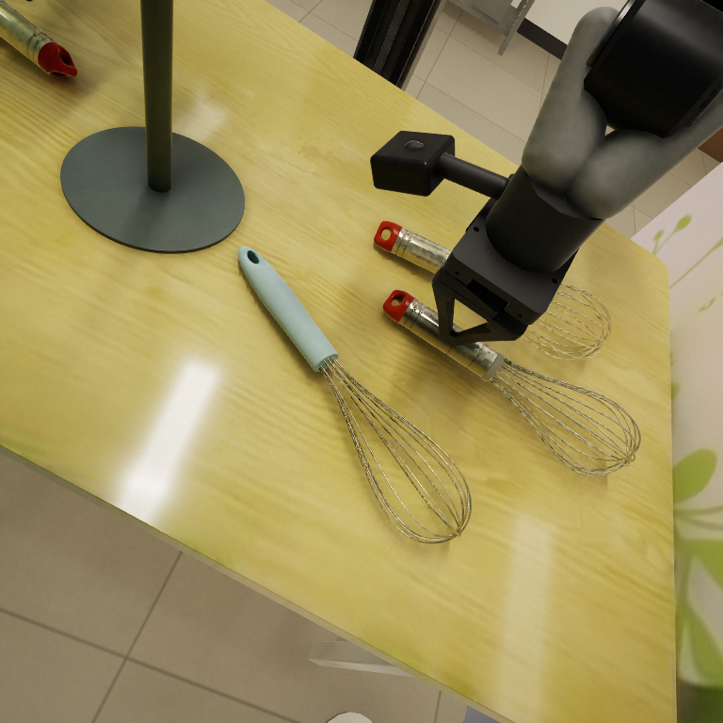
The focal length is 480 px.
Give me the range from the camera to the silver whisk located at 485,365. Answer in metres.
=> About 0.400 metres
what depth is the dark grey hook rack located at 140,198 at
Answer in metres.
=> About 0.386 metres
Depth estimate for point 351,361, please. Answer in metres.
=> About 0.389 metres
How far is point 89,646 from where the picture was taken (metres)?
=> About 0.817 metres
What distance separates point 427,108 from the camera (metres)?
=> About 0.631 metres
